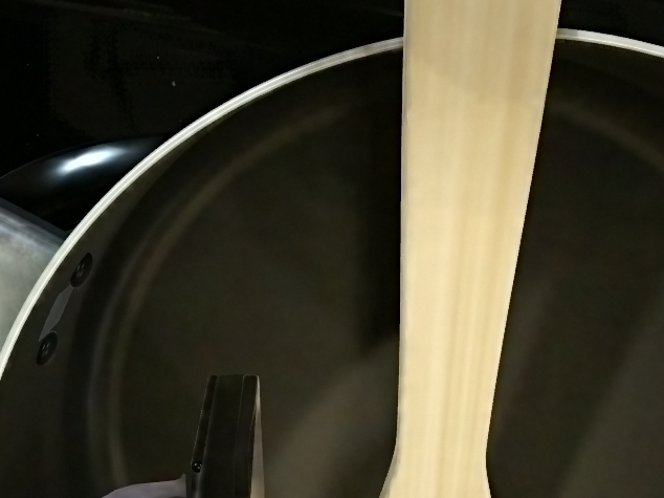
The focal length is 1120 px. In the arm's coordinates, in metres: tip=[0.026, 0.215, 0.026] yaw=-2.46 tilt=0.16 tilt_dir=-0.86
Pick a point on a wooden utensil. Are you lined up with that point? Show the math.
Wooden utensil: at (454, 235)
Going straight down, the gripper lands at: (450, 326)
Offset right in the picture ≈ -0.001 m
Offset up in the picture ≈ 0.020 m
Picture right, in the arm's axes = (cos(yaw), sin(yaw)) = (cos(-2.46), sin(-2.46)) = (-0.777, -0.630)
Picture up, in the arm's axes = (-sin(yaw), cos(yaw)) = (0.630, -0.777)
Move = offset right × picture right + offset up × picture up = -0.001 × (-0.777, -0.630) + 0.020 × (0.630, -0.777) = (0.013, -0.015) m
New position = tip + move = (0.026, 0.215) + (0.013, -0.015) = (0.039, 0.200) m
Distance to move = √(0.013² + (-0.015)²) = 0.01985 m
Lined up (within 0.02 m)? 0.01985 < 0.02, so yes
